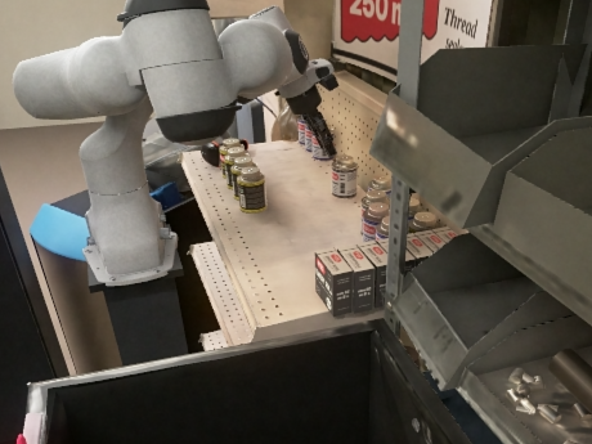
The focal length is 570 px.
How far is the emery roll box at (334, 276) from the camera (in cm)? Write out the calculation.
True span ≈ 12.4 cm
Opposite edges: (334, 248), (334, 316)
Span in pixels = 316 - 248 = 68 px
Distance = focal length * true span / span in pixels = 570 * 12.4 / 68 = 103.9 cm
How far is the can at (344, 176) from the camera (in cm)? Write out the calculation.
True span ≈ 10.9 cm
Opposite edges: (344, 154), (344, 199)
Span in pixels = 199 - 154 = 45 px
Distance = focal length * true span / span in pixels = 570 * 10.9 / 45 = 138.1 cm
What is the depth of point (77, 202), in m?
2.216
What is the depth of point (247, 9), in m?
1.490
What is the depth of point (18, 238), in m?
1.937
